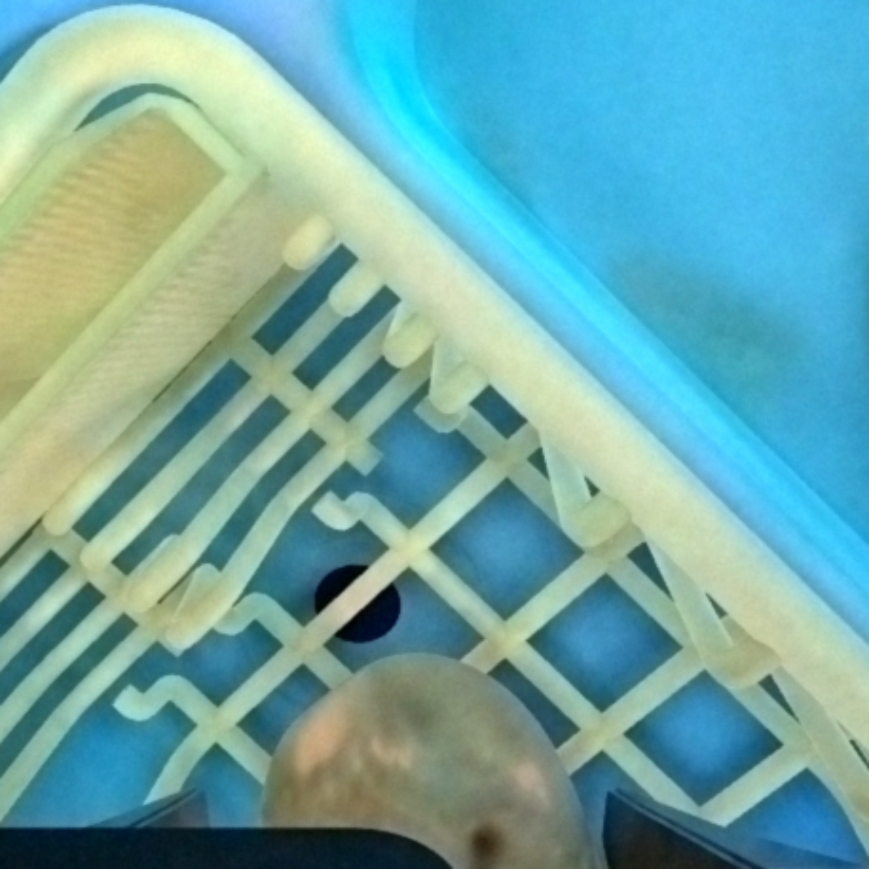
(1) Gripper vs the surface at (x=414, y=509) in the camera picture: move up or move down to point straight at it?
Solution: up
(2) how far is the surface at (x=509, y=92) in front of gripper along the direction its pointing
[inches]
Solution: approximately 2.2 in
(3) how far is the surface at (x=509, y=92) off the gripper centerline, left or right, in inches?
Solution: right by 0.7 in
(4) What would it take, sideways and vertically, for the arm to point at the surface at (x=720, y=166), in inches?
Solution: right by 2.1 in, then up by 3.7 in
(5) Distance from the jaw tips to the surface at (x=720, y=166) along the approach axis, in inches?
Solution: approximately 2.0 in
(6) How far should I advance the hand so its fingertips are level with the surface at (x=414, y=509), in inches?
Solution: approximately 1.5 in
